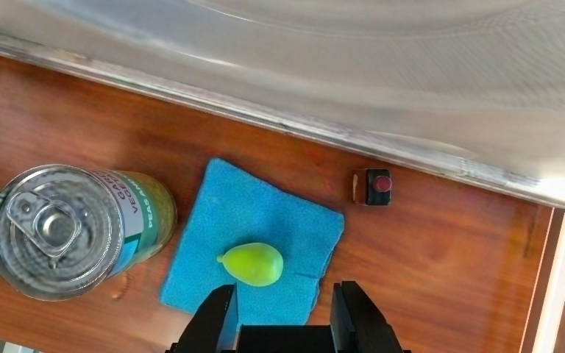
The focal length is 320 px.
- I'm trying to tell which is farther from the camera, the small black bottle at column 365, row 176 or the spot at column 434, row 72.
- The small black bottle at column 365, row 176.
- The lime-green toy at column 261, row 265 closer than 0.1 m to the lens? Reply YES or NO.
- NO.
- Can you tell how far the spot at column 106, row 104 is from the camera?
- 23.7 cm.
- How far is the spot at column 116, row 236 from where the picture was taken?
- 15.7 cm.
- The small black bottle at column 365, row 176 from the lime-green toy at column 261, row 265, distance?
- 8.4 cm.
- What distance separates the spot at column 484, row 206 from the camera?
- 23.3 cm.
